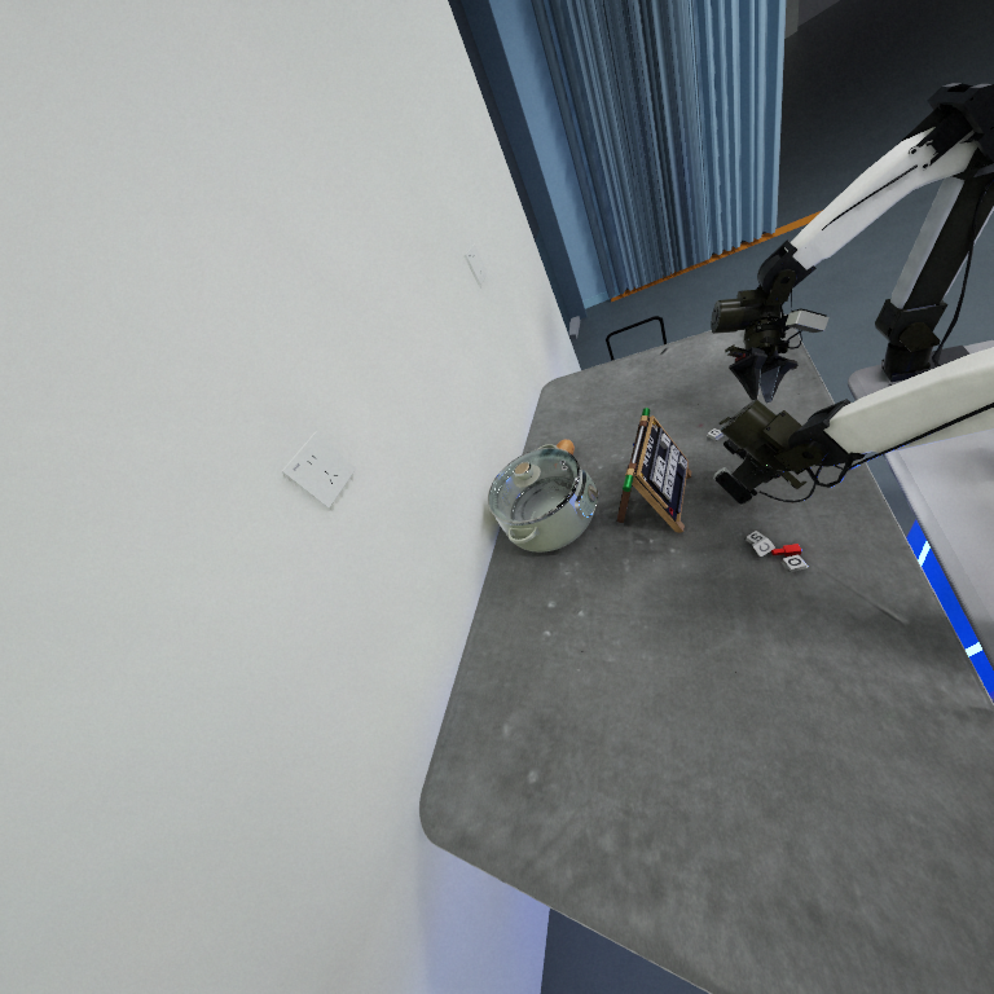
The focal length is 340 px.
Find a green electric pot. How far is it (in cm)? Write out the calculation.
Position in the image: (554, 533)
Opposite edges: (512, 541), (597, 490)
Size in pixels = √((597 - 512)² + (541 - 490)²) = 99 px
True size ≈ 22.5 cm
Distance = focal length · true size / size in pixels = 340 · 22.5 / 99 = 77.3 cm
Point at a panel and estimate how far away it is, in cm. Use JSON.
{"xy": [659, 474], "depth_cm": 66.8}
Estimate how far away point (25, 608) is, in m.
0.30
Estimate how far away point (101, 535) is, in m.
0.34
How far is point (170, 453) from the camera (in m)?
0.39
